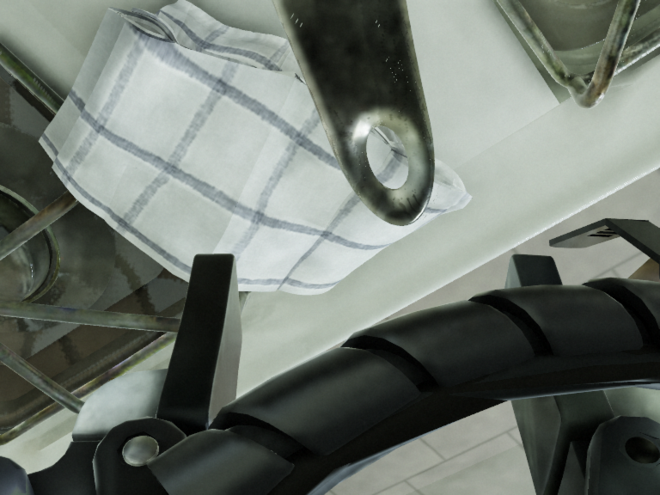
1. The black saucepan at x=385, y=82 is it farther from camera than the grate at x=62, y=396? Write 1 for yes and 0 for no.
0
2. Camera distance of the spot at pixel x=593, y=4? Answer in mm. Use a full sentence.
The depth of the spot at pixel x=593, y=4 is 326 millimeters.
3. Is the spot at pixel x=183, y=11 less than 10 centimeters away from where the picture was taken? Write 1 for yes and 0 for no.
0
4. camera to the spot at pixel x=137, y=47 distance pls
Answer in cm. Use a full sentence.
The estimated depth of the spot at pixel x=137, y=47 from the camera is 27.1 centimeters.
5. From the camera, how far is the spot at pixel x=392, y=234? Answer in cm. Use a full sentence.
In camera coordinates, the spot at pixel x=392, y=234 has a depth of 33.9 centimeters.
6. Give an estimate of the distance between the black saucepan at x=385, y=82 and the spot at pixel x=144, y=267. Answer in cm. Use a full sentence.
A string stretched from the black saucepan at x=385, y=82 to the spot at pixel x=144, y=267 would measure 29.6 centimeters.
